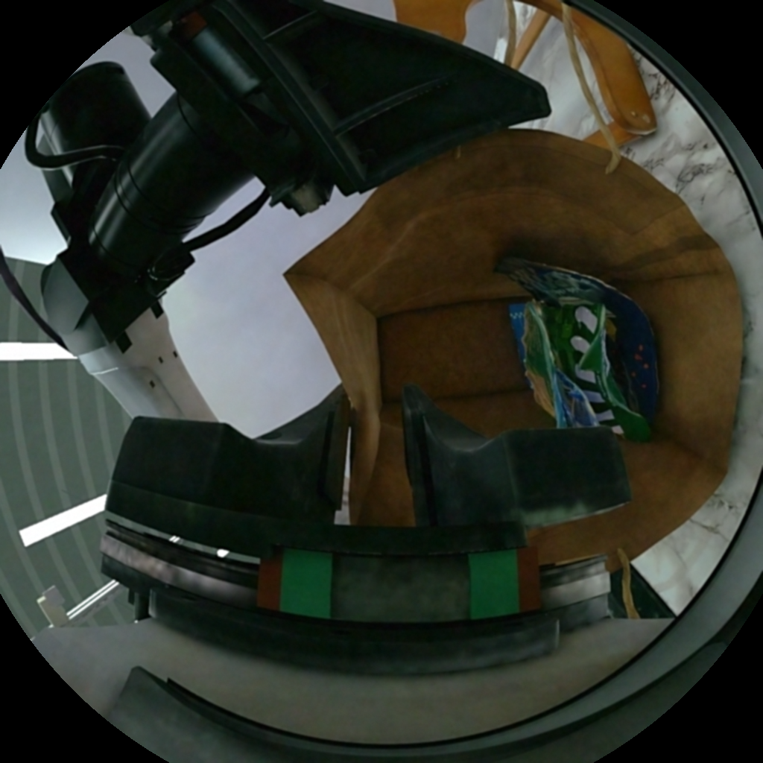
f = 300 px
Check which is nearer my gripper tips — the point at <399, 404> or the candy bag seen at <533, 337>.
The candy bag seen at <533, 337>.

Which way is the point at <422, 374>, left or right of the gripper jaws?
Right for the point at <422, 374>.

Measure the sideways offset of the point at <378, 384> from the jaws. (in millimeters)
6 mm to the left, more or less.

